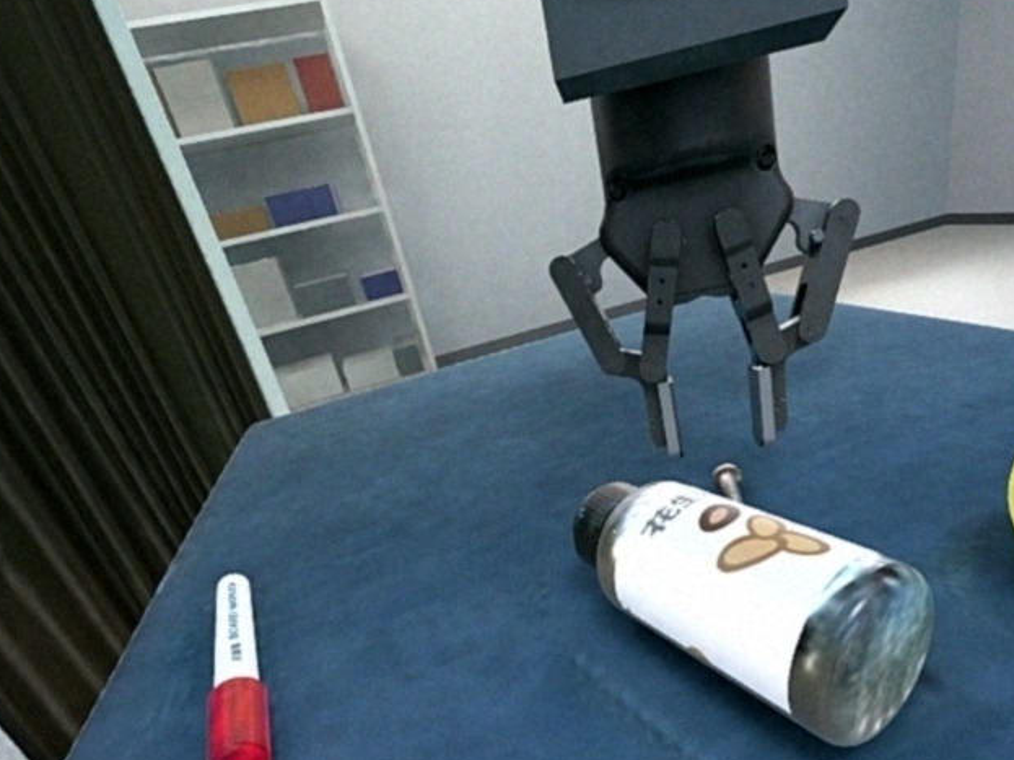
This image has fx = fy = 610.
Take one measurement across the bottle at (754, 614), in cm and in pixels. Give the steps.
Actual span ~ 5.2 cm
Edges: (724, 675), (799, 525)
Apparent span = sqrt((799 - 724)**2 + (675 - 525)**2) = 168 px
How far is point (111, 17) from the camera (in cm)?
77.6
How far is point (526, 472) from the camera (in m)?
0.399
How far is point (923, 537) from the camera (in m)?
0.260
